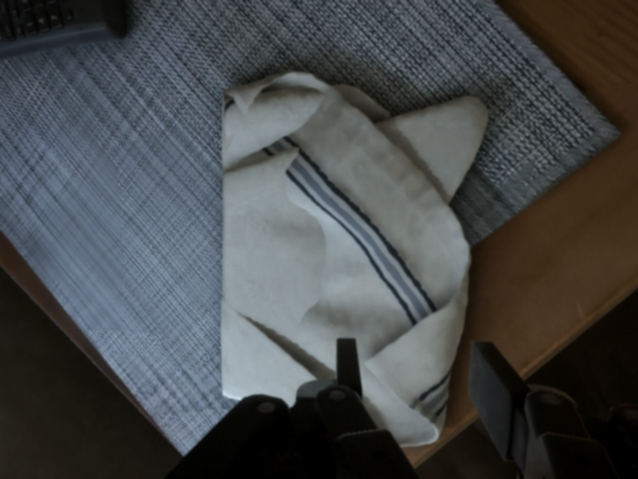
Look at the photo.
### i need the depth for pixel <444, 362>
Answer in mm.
~231 millimetres

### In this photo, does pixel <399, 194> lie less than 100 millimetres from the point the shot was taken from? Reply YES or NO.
NO

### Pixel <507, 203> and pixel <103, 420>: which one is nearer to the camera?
Pixel <507, 203>

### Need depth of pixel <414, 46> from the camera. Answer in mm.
~218 millimetres

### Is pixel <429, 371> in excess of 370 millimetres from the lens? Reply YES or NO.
NO

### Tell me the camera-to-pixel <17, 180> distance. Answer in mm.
~321 millimetres

